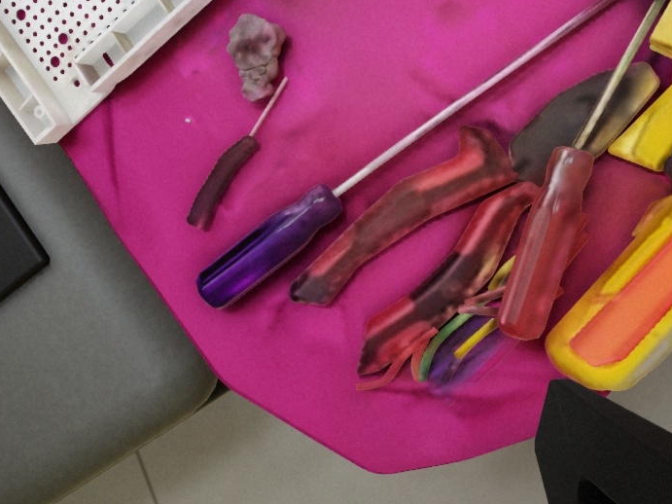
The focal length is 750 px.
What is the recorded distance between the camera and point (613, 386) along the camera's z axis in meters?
0.31

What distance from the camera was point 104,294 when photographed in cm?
49.3

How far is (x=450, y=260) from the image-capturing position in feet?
1.05

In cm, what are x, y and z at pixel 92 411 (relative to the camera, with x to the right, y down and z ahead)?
(-16.4, 10.8, 50.2)

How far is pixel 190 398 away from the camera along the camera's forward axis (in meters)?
0.51

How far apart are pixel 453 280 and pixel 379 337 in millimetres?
40

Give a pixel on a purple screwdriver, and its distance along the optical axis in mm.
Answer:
(304, 219), 321 mm

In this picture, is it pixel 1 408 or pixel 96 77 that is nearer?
pixel 96 77

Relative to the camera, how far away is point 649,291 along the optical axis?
29.4 cm

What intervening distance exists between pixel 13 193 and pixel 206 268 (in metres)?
0.22

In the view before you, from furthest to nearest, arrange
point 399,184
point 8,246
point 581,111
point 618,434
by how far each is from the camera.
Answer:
point 8,246, point 399,184, point 581,111, point 618,434

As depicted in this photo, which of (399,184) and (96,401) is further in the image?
(96,401)

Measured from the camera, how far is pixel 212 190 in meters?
0.34

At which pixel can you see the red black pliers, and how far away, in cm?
(383,339), 32.8 cm

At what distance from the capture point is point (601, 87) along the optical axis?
0.30 m

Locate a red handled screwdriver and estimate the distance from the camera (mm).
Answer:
[561,222], 287 mm

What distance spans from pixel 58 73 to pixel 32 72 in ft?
0.04

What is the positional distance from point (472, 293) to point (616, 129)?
0.279 feet

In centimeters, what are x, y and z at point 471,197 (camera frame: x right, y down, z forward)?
(5.6, -2.3, 31.5)

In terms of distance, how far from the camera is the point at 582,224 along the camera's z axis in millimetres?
310
